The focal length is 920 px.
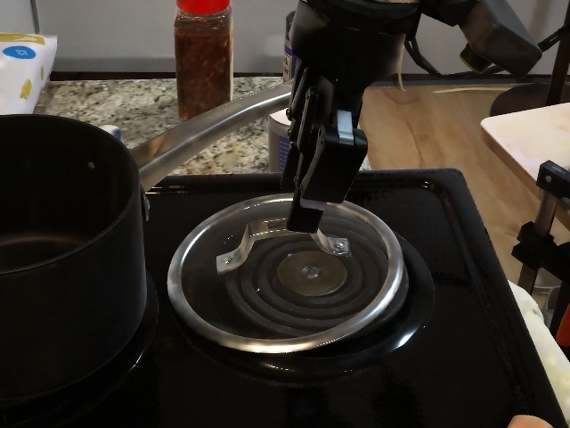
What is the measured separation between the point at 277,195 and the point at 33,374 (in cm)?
26.5

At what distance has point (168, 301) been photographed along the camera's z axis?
0.685 m

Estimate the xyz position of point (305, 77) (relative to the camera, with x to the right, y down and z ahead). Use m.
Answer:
(0.014, -0.090, 0.606)

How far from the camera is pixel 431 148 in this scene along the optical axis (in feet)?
8.235

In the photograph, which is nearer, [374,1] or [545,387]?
[374,1]

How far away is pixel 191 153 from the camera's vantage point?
66.5cm

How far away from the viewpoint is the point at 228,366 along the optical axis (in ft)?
2.081

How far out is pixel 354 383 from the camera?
62.5 cm

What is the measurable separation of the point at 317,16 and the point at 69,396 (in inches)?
12.69

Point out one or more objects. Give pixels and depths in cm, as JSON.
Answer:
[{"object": "glass lid", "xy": [313, 292], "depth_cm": 65.4}]

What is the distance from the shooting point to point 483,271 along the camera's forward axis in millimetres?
712

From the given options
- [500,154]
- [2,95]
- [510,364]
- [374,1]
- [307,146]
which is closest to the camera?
[374,1]

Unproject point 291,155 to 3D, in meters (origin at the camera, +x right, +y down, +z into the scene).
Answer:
(0.005, -0.042, 0.659)

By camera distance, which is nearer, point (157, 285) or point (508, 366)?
point (508, 366)

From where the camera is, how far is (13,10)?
2151 mm

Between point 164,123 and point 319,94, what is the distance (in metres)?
0.426

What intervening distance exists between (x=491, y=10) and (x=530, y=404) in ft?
0.848

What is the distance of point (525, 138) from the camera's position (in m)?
1.115
